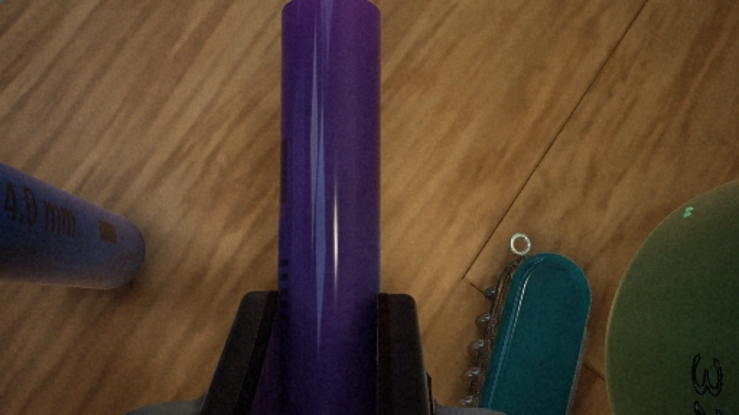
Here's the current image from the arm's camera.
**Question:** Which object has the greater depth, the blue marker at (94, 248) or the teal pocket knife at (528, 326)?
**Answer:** teal pocket knife

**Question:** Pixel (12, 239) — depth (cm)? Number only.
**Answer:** 8.8

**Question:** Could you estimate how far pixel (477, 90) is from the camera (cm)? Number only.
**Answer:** 17.3

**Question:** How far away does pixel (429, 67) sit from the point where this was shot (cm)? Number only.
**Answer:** 17.3

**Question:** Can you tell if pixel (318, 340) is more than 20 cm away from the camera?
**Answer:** No

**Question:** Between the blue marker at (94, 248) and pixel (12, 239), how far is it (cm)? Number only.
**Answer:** 3.3

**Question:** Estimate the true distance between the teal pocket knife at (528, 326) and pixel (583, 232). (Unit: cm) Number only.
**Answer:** 3.5

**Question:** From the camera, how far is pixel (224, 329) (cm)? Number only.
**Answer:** 15.8

